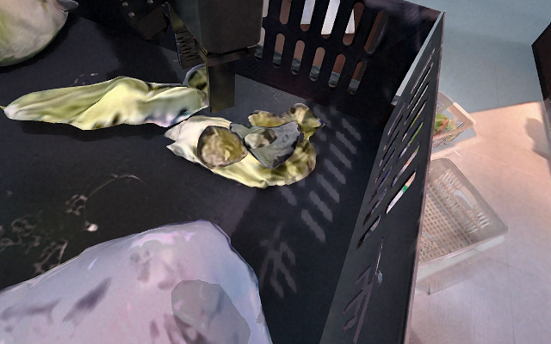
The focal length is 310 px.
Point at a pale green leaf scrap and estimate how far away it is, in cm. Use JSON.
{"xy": [267, 138], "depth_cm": 32.6}
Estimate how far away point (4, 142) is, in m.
0.313
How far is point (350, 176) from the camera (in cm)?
35.1
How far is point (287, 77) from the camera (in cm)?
40.7
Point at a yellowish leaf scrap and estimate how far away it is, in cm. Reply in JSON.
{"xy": [219, 148], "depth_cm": 31.3}
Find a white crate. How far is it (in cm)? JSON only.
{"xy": [460, 180], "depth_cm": 129.9}
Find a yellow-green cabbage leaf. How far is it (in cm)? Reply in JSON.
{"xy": [147, 99], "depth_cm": 27.8}
